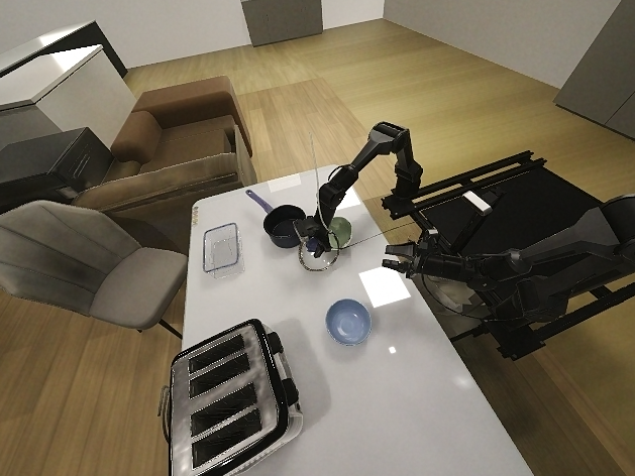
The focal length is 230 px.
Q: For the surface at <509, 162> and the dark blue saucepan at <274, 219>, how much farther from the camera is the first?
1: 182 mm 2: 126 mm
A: 1
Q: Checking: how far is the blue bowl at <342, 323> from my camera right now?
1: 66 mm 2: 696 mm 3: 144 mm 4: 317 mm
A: 2
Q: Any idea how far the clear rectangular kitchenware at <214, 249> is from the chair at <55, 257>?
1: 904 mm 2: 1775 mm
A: 1
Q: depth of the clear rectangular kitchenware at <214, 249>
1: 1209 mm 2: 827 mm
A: 2
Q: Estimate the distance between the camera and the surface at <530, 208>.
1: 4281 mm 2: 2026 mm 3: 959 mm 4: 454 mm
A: 3
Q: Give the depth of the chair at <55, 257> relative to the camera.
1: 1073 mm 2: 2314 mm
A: 1
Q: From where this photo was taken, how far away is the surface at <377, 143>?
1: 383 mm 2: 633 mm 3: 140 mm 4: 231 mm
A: 2
